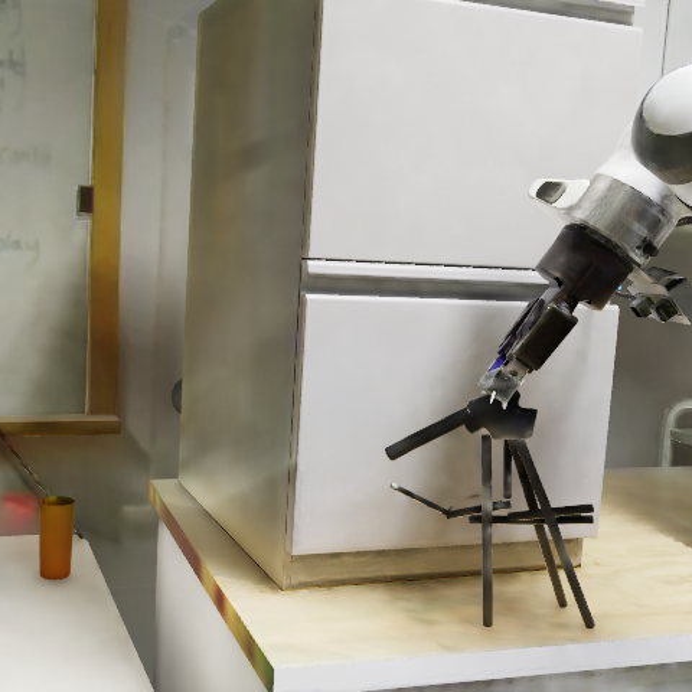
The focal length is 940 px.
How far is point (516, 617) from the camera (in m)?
0.956
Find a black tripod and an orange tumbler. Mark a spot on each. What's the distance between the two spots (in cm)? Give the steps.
Black tripod: pixel (519, 426), depth ≈ 90.0 cm
Orange tumbler: pixel (52, 552), depth ≈ 147.8 cm
Gap across the image ≈ 62.0 cm
Depth gap = 147.8 - 90.0 = 57.8 cm
Total distance = sqrt(gap across the image^2 + depth gap^2) = sqrt(62.0^2 + 57.8^2) = 84.8 cm
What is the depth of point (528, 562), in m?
1.093
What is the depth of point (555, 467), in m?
1.060
